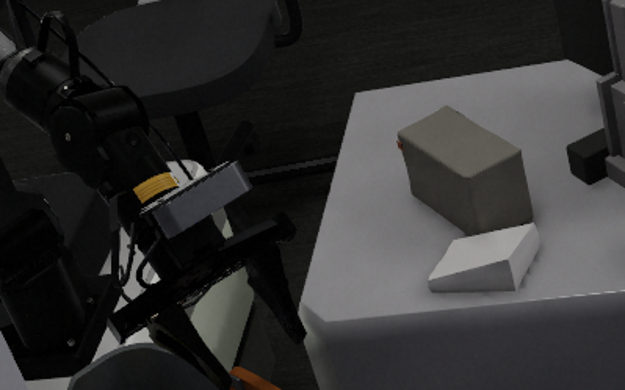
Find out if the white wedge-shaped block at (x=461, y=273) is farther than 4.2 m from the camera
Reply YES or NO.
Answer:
NO
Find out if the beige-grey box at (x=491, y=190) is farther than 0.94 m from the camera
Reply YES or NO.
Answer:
YES
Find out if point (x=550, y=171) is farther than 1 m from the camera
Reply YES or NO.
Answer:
YES
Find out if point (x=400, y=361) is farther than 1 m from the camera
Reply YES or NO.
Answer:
YES
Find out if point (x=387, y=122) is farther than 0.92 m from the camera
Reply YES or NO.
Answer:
YES
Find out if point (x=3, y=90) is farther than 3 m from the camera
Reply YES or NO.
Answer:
NO
